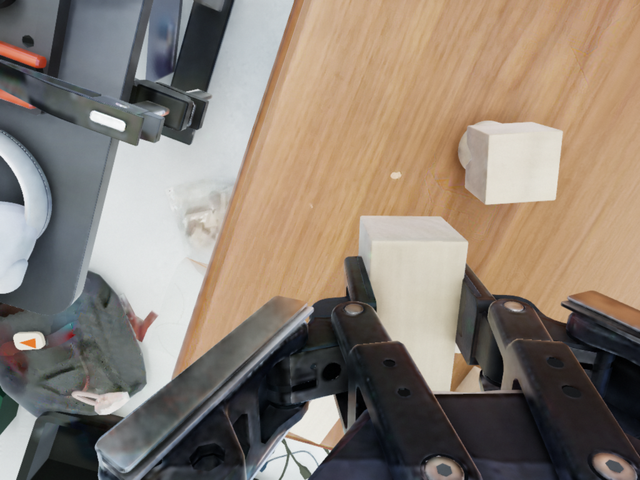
1. Is the wooden block near 518,149 rightward of where the gripper currently is? Reply YES or NO.
YES
2. How far is the wooden block near 518,149 from where the picture was taken? (Unit: millimeters) Answer in a sentence.
The wooden block near 518,149 has a depth from the camera of 190 mm.
3. How much do I need to move up or down, in my own frame, to center the gripper on the wooden block near 518,149? (Unit: millimeters) Answer in a sentence.
In the gripper frame, the vertical correction needed to align with the wooden block near 518,149 is 41 mm up.
